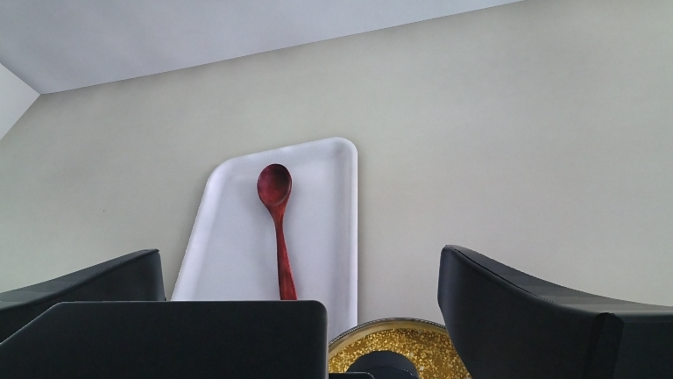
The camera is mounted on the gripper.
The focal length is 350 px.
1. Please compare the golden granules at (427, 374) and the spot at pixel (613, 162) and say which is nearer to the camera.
The golden granules at (427, 374).
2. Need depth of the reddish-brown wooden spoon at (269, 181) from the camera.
40.7 centimetres.
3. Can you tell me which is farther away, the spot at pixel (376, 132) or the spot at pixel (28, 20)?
The spot at pixel (28, 20).
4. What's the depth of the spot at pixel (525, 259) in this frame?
28.5 centimetres.
